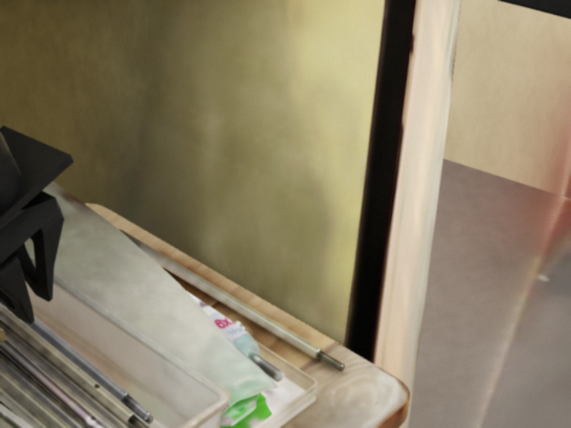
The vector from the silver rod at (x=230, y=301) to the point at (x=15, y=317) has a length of 17 cm.
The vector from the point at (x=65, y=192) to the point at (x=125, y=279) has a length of 11 cm.
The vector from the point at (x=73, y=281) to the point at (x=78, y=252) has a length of 3 cm.
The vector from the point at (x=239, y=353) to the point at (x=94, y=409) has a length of 11 cm.
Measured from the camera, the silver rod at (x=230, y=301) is 157 cm away.
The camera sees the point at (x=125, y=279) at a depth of 153 cm.
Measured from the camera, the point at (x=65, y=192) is 161 cm away.
